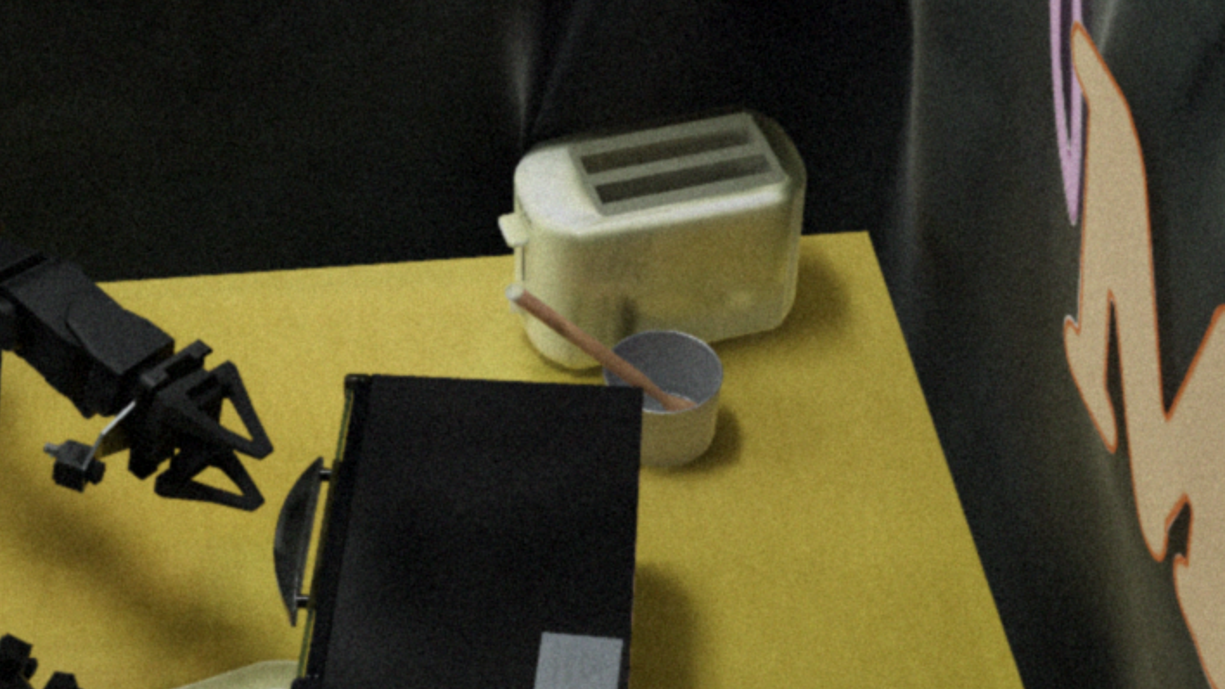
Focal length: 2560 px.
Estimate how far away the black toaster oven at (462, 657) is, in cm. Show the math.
Real size ≈ 22.5 cm
Edges: (301, 650), (629, 666)
Apparent size = √((629 - 301)² + (666 - 650)²) = 328 px
Distance from the camera = focal length · real size / apparent size = 2560 · 22.5 / 328 = 175.6 cm
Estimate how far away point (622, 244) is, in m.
2.16
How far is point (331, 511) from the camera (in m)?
1.85
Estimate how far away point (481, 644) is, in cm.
175.5
